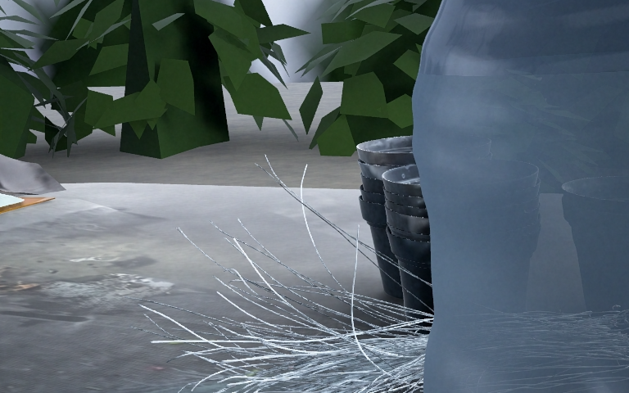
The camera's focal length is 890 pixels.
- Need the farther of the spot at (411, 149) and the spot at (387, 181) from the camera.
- I think the spot at (411, 149).
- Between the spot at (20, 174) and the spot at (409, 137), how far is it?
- About 128 centimetres, straight-line.
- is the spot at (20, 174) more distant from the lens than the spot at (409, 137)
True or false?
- true
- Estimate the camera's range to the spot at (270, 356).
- It's about 61 centimetres away.
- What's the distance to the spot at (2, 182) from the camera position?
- I'd estimate 204 centimetres.
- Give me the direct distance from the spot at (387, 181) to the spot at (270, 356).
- Looks like 27 centimetres.
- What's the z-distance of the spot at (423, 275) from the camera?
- Depth: 83 centimetres.
